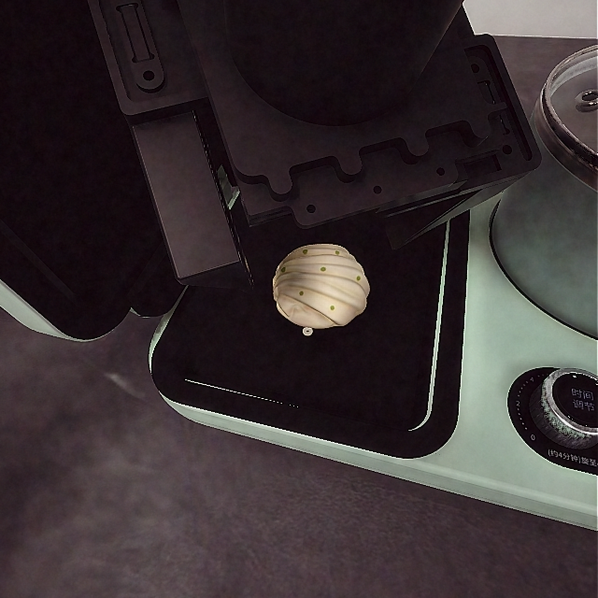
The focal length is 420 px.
Say the depth of the cream twisted bun @ (308, 279). (Unit: inches)
=> About 9.2 inches
Say the depth of the spot at (285, 64). (Unit: inches)
=> About 3.7 inches
Say the depth of the spot at (120, 59). (Unit: inches)
=> About 5.1 inches
